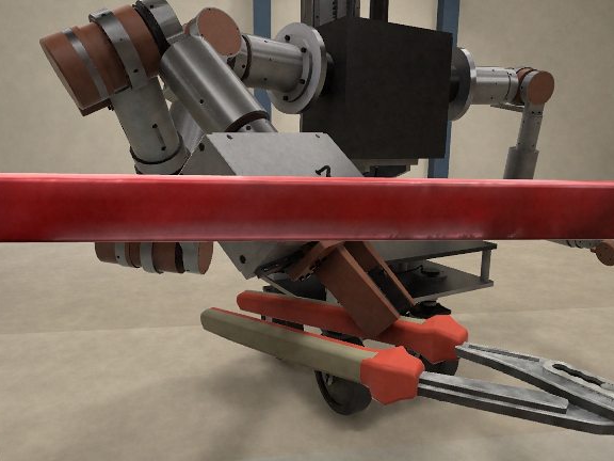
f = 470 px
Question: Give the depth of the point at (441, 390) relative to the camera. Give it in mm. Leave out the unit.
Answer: 252

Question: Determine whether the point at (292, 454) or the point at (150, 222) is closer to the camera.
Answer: point at (150, 222)

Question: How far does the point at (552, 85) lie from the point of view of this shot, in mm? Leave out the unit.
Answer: 1174

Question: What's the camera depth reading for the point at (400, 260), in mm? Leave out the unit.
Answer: 952

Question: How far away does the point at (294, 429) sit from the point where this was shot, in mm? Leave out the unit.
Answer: 1022

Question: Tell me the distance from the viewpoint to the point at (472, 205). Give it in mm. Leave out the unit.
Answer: 199

